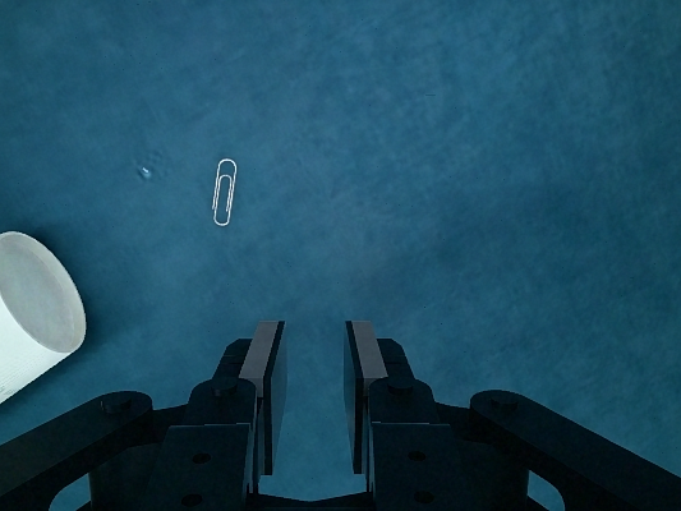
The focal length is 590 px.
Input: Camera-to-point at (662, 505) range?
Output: 8.0 centimetres
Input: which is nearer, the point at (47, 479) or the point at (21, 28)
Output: the point at (47, 479)
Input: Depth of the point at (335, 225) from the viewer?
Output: 25.5 centimetres
